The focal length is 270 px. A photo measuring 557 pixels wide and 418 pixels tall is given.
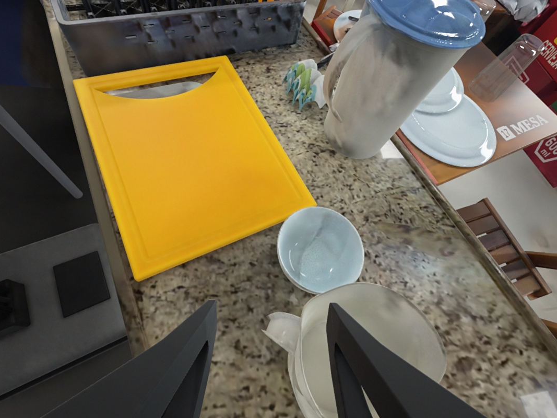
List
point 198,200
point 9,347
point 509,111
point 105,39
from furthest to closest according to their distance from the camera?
1. point 9,347
2. point 509,111
3. point 105,39
4. point 198,200

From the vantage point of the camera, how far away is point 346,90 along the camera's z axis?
449 mm

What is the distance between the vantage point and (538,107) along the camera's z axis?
757 millimetres

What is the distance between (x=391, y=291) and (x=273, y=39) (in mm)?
623

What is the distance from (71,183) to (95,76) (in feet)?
3.18

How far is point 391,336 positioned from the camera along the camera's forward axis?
312mm

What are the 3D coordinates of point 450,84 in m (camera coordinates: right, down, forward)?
(0.421, -0.305, 0.668)

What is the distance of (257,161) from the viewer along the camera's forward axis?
0.49 m

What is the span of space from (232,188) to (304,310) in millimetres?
262

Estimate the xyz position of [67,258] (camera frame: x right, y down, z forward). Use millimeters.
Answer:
(-799, 187, 1049)

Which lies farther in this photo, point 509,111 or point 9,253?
point 9,253

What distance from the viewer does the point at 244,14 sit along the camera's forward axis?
1.859ft

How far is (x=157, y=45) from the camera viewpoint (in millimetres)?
539

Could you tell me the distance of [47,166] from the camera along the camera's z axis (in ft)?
3.67

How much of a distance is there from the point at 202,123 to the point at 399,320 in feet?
1.46

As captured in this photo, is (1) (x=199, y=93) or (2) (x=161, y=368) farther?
(1) (x=199, y=93)

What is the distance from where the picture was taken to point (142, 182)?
1.435 feet
